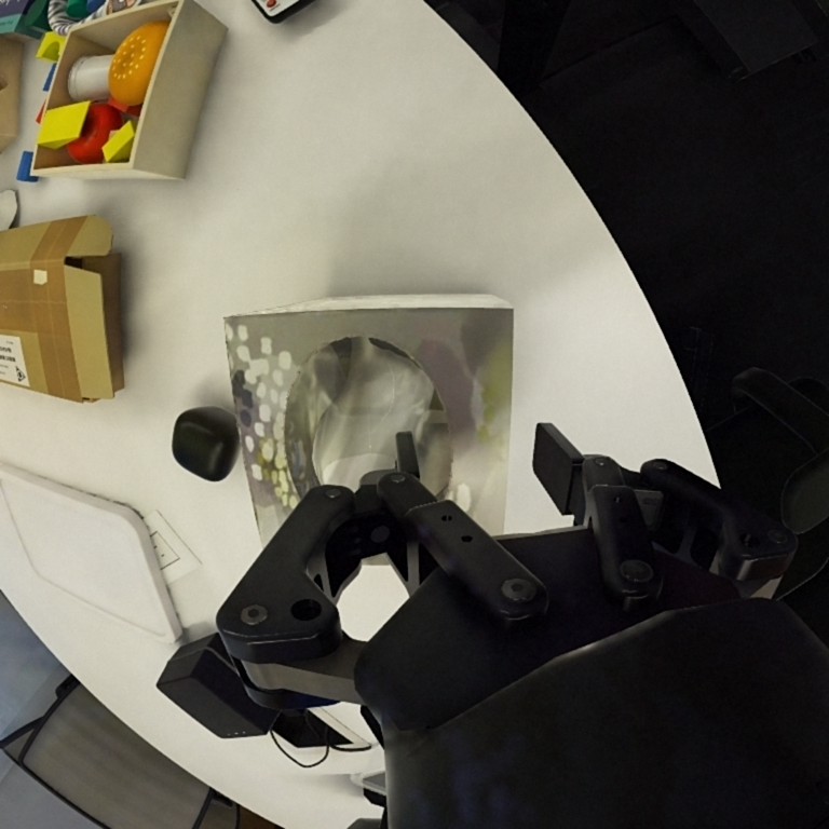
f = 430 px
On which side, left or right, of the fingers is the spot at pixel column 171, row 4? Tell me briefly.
Left for the spot at pixel column 171, row 4.
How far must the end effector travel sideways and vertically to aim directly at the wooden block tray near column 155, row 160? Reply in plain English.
19.1 cm to the left and 16.0 cm up to line up with the wooden block tray near column 155, row 160.
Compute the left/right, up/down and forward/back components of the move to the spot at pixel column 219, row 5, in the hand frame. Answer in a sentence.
16.8 cm to the left, 30.7 cm up and 15.4 cm forward to get there.
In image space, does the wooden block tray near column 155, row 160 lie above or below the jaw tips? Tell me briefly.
The wooden block tray near column 155, row 160 appears above the jaw tips in the image.
